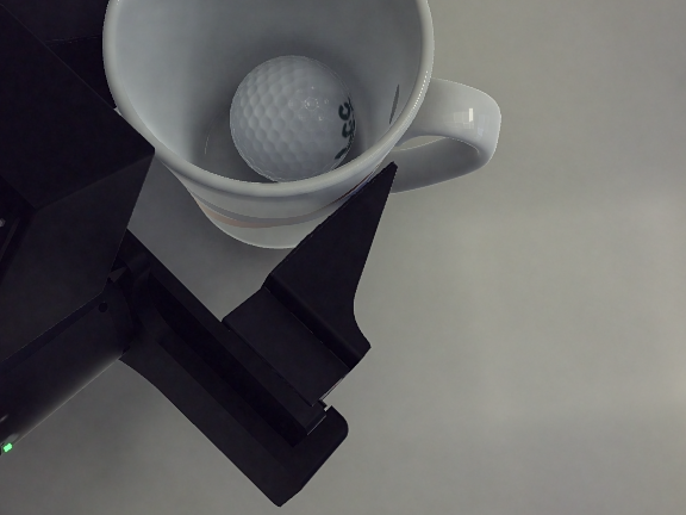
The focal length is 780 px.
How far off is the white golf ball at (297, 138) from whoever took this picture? 25.0 centimeters
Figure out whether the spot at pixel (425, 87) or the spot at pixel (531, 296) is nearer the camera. the spot at pixel (425, 87)
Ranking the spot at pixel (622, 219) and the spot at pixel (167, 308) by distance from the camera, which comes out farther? the spot at pixel (622, 219)
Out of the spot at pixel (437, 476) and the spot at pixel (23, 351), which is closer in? the spot at pixel (23, 351)
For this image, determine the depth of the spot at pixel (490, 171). 31.9 centimeters
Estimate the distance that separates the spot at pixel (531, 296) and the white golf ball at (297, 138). 11.9 centimeters
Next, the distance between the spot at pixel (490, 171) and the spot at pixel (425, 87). 12.9 centimeters
